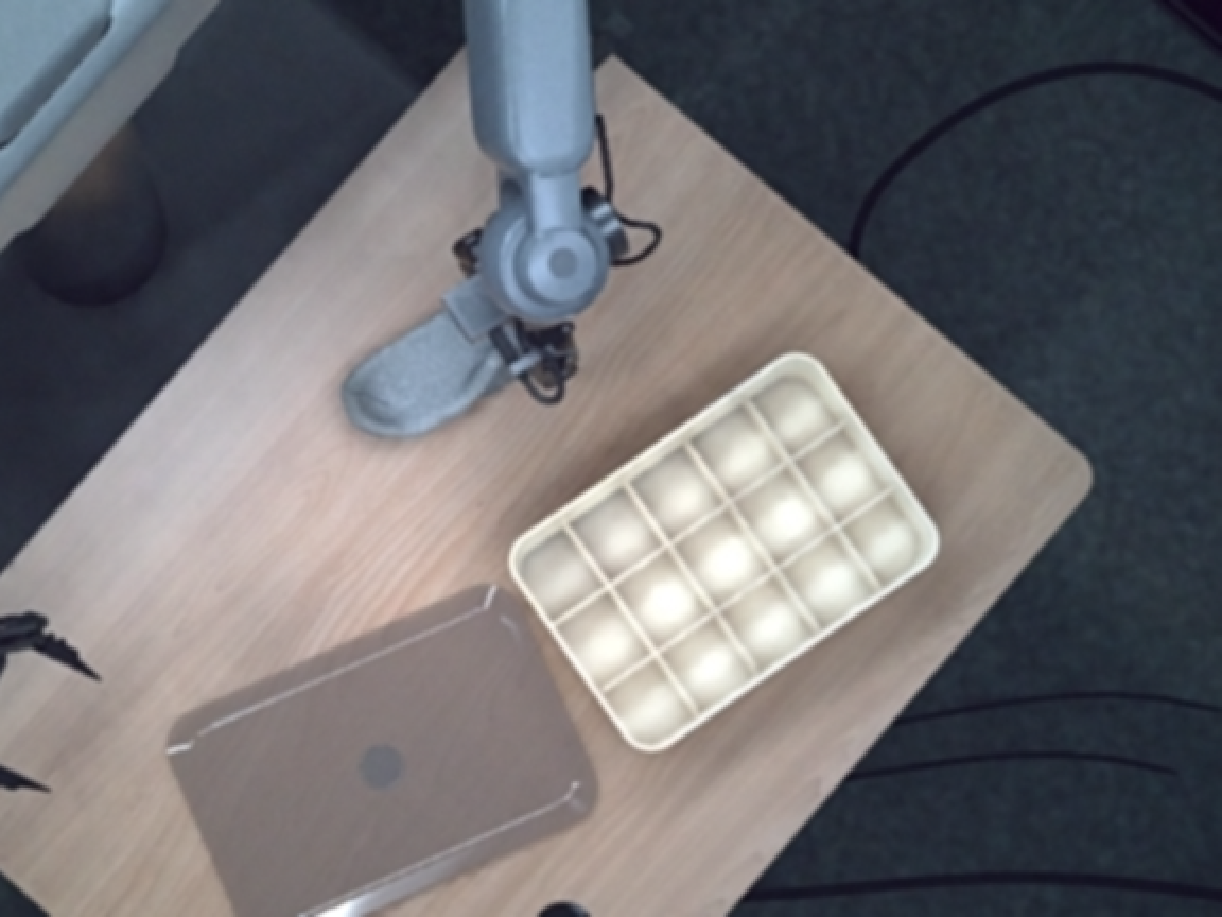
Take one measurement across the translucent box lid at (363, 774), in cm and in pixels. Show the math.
Actual size ≈ 29.7 cm
Edge pixels: (205, 844), (557, 689)
Size in the image = √((557 − 205)² + (844 − 689)²) = 385 px
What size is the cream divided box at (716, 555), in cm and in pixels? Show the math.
Actual size ≈ 28.9 cm
Edge pixels: (571, 657), (878, 444)
Size in the image = √((878 − 571)² + (657 − 444)²) = 374 px
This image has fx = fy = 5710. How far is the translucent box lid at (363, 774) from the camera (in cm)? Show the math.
Depth = focal length × actual size / size in the image = 5710 × 29.7 / 385 = 440.5 cm
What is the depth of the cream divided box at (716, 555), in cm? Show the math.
Depth = focal length × actual size / size in the image = 5710 × 28.9 / 374 = 441.2 cm
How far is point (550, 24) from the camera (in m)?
4.073
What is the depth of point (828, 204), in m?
5.096
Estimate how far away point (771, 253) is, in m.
4.453
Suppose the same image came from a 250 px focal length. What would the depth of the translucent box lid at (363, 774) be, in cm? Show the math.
Depth = focal length × actual size / size in the image = 250 × 29.7 / 385 = 19.3 cm
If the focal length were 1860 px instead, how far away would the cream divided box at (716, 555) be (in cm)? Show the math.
Depth = focal length × actual size / size in the image = 1860 × 28.9 / 374 = 143.7 cm
